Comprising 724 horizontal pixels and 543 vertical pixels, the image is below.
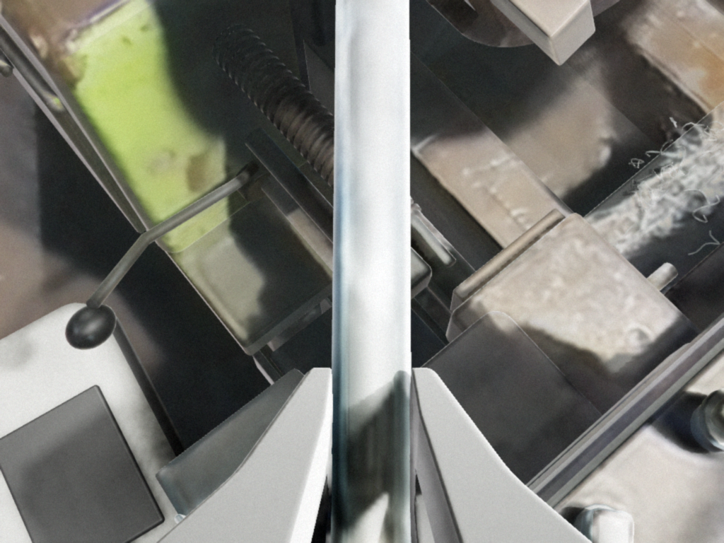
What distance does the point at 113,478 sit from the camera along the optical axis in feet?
3.208

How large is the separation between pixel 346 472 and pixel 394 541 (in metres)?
0.011

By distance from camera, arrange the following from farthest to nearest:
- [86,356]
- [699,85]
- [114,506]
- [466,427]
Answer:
1. [86,356]
2. [114,506]
3. [699,85]
4. [466,427]

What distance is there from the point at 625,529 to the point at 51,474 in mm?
944

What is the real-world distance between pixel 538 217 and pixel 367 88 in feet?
1.695

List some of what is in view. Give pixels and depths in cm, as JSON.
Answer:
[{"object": "black knob lever", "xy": [99, 324], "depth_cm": 60.2}]

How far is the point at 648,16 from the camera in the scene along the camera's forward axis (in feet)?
2.298

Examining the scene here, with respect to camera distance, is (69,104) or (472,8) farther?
(69,104)

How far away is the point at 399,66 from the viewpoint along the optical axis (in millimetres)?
120

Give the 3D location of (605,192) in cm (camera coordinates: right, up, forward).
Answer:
(24.3, 7.9, 78.6)

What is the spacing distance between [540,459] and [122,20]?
0.412 m

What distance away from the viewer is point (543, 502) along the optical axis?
73 mm

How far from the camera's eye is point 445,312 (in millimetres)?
1014

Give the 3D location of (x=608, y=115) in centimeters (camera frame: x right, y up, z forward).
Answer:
(25.6, 16.2, 81.8)

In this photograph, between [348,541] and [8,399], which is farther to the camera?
[8,399]

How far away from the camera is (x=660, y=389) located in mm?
259

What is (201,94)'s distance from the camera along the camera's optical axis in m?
0.676

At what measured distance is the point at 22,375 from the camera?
3.386 ft
